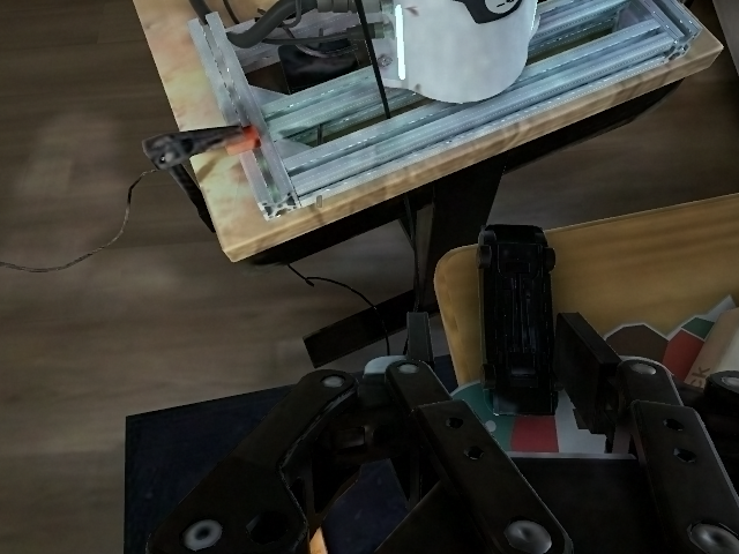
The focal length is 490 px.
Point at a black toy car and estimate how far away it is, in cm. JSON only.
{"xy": [531, 335], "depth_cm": 17.3}
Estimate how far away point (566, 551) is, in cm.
6.6
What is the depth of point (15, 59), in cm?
154.9
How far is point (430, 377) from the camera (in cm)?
11.8
